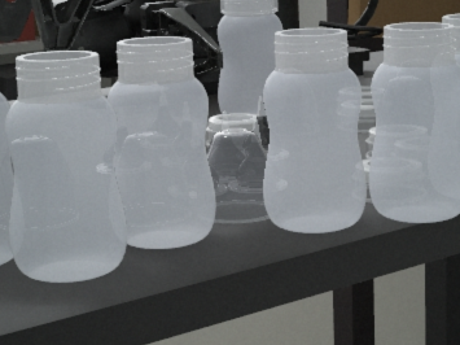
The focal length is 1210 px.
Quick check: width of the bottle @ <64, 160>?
45 mm
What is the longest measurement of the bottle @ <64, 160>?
107 mm
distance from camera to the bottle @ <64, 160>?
528 mm
